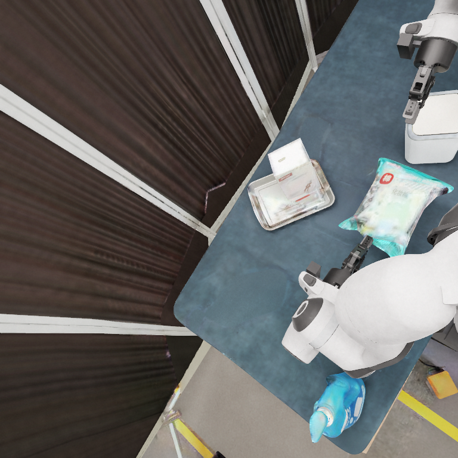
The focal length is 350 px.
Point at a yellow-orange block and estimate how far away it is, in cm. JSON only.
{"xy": [438, 383], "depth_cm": 146.2}
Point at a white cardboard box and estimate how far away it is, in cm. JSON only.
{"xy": [303, 179], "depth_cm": 108.1}
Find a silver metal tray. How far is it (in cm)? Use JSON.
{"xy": [263, 205], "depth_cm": 121.1}
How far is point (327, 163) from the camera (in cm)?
117.1
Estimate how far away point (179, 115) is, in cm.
136.5
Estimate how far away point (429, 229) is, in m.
1.01
